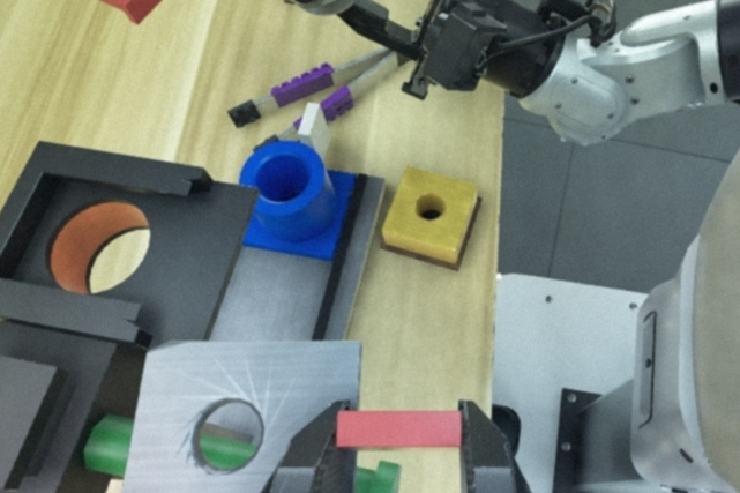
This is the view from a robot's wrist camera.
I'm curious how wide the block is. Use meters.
0.056
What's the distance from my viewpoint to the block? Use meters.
0.371
